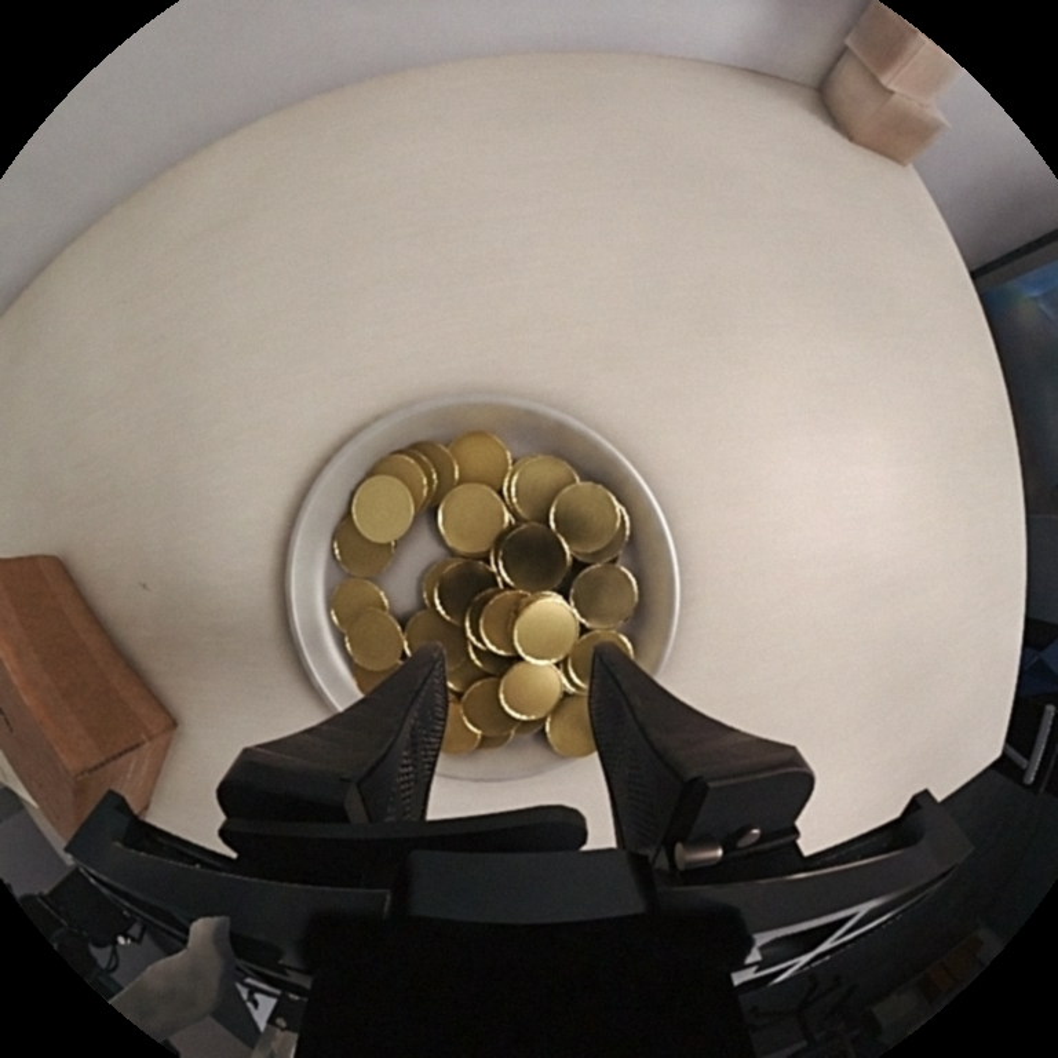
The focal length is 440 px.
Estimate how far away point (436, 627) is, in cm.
21.2
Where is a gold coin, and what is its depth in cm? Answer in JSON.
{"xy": [532, 571], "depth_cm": 20.8}
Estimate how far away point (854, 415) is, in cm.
21.5
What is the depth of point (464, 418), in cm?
20.7
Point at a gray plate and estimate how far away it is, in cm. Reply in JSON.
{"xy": [318, 630], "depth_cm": 21.5}
